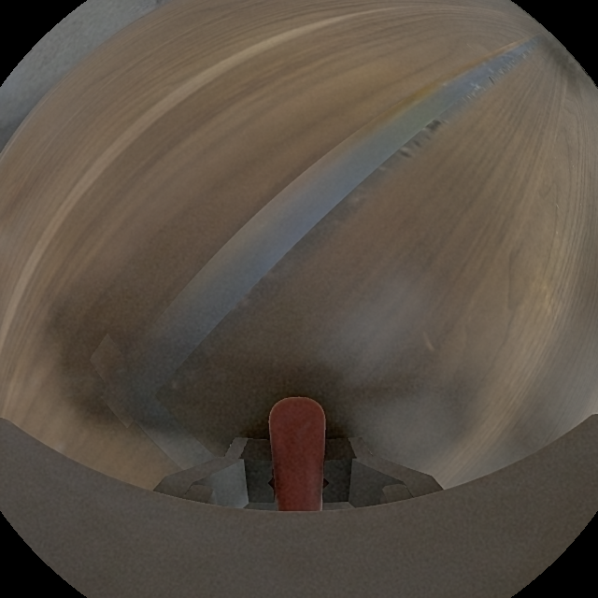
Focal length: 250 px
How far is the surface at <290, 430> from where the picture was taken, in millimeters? 62
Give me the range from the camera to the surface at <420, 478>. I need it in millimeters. 45
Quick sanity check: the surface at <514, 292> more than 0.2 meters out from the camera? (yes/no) No
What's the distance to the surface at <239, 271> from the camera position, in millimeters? 85
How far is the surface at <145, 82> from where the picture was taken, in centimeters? 8.7
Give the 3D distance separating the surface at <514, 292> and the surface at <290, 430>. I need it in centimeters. 11.5
